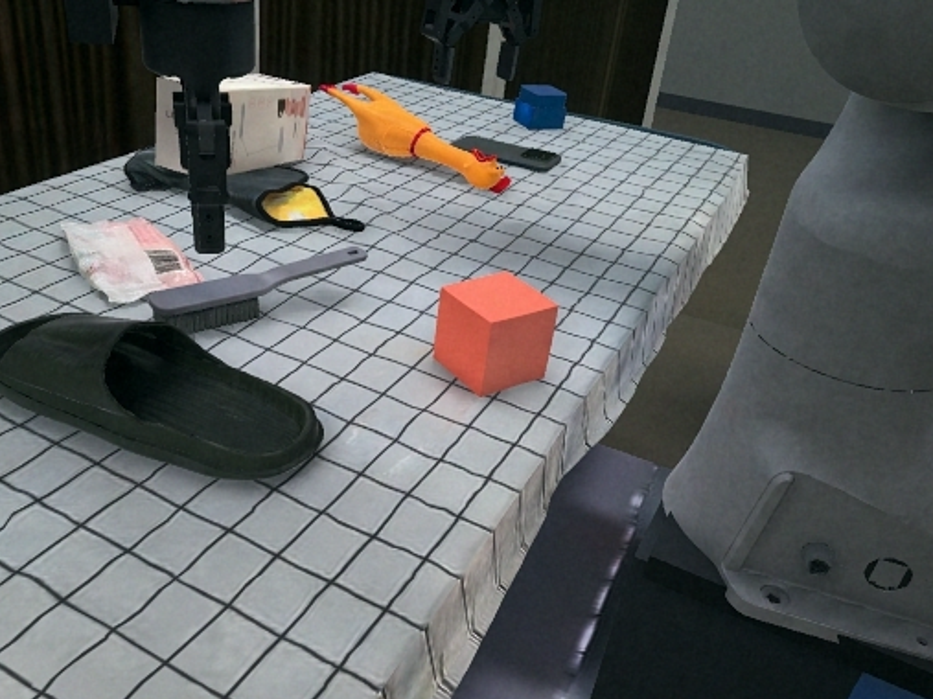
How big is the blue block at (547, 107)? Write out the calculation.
Real size ≈ 8.3 cm
Opposite edges: (515, 107), (566, 107)
Apparent size = 566 - 515 = 51 px
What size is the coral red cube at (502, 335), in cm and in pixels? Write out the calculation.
Real size ≈ 9.5 cm
Opposite edges: (436, 327), (551, 342)
Apparent size = sqrt((551 - 436)^2 + (342 - 327)^2) = 116 px
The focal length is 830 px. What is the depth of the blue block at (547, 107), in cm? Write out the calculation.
Distance from the camera = focal length * real size / apparent size = 830 * 8.3 / 51 = 135.1 cm
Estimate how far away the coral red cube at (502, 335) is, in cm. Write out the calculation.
Distance from the camera = focal length * real size / apparent size = 830 * 9.5 / 116 = 68.0 cm
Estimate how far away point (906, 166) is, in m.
0.413
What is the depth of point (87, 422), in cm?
57.7
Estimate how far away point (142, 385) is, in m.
0.621
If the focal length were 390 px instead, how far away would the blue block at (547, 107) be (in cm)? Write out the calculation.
Distance from the camera = focal length * real size / apparent size = 390 * 8.3 / 51 = 63.5 cm
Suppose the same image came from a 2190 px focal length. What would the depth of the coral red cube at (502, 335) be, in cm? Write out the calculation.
Distance from the camera = focal length * real size / apparent size = 2190 * 9.5 / 116 = 179.4 cm
